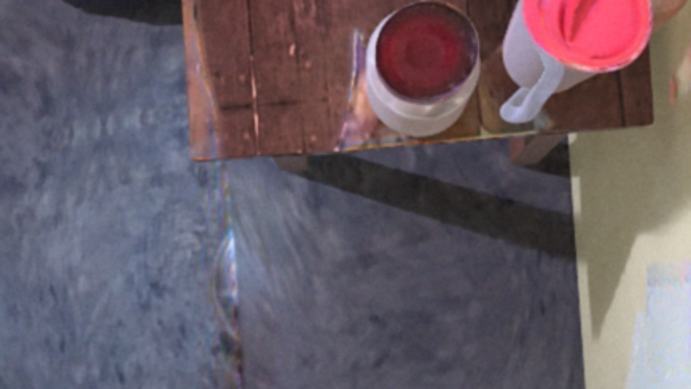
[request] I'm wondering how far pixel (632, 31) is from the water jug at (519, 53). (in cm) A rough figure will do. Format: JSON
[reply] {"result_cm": 14}
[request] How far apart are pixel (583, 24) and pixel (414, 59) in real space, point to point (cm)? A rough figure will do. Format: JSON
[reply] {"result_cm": 18}
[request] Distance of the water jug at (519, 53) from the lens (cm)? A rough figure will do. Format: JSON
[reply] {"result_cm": 125}
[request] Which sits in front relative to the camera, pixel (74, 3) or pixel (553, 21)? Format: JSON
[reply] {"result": "pixel (553, 21)"}
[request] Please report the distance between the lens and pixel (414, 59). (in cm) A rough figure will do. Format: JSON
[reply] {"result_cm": 120}
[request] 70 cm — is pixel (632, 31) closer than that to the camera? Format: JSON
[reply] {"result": false}
